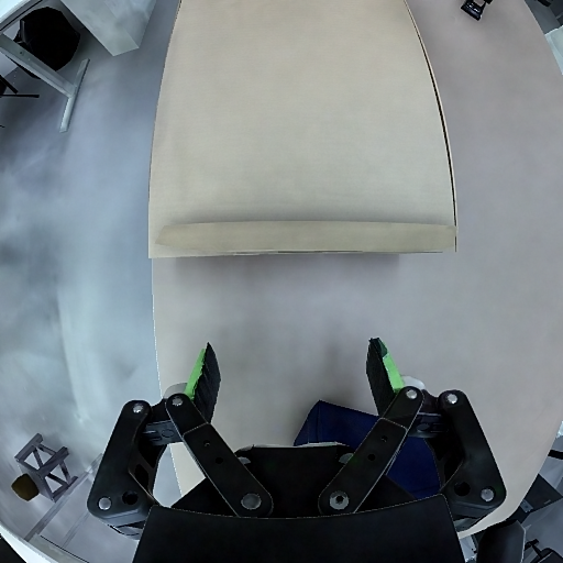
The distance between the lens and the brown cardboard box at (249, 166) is fourteen centimetres.
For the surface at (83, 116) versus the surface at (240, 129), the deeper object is the surface at (83, 116).
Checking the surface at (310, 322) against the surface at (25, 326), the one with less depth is the surface at (310, 322).
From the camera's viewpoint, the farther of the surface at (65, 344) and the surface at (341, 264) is the surface at (65, 344).
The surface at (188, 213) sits fourteen centimetres from the camera.
